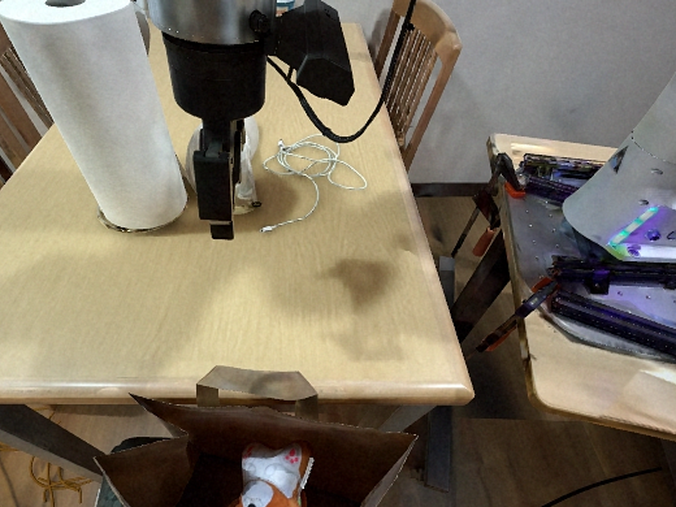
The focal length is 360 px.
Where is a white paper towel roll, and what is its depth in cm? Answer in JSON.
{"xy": [133, 186], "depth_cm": 52.0}
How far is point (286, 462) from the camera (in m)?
0.434
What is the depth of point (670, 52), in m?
1.370
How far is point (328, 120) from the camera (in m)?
0.829
